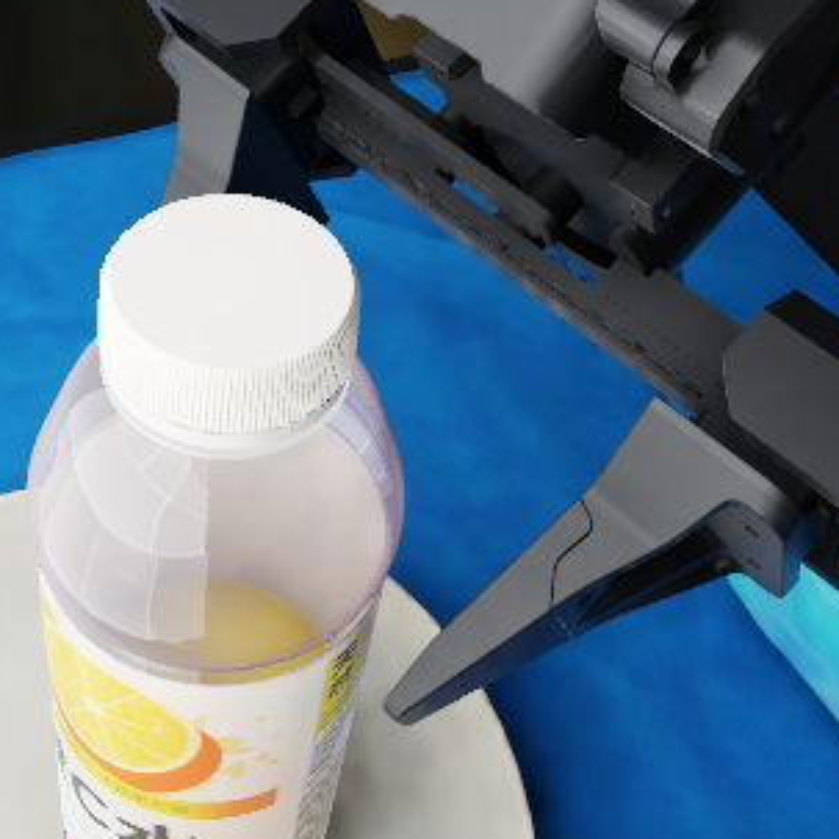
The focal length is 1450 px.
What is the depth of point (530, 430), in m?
0.46
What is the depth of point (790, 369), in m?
0.23
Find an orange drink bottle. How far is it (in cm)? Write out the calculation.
Position in the image: (167, 771)
Opposite edges: (44, 639), (364, 660)
Span in pixels = √((364 - 44)² + (660 - 639)²) = 321 px
Real span ≈ 5.9 cm
Depth = focal length · real span / span in pixels = 1450 · 5.9 / 321 = 26.7 cm
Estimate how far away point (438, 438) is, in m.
0.46
